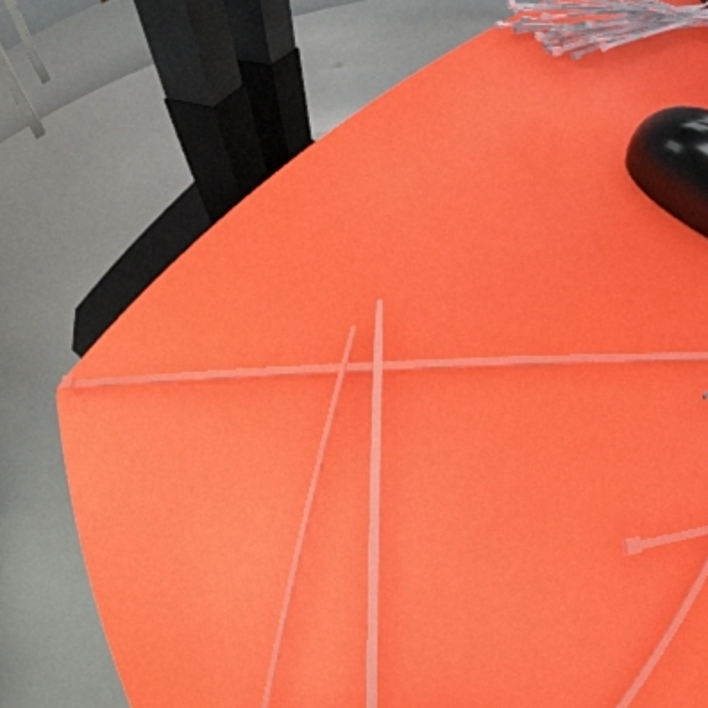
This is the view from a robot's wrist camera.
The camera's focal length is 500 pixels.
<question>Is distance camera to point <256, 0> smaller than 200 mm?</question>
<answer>No</answer>
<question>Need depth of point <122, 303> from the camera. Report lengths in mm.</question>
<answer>790 mm</answer>
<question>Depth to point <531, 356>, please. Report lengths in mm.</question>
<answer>130 mm</answer>
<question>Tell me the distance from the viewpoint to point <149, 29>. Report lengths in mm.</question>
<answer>398 mm</answer>
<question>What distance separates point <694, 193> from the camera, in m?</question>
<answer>0.143 m</answer>
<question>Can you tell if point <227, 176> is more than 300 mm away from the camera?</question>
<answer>Yes</answer>
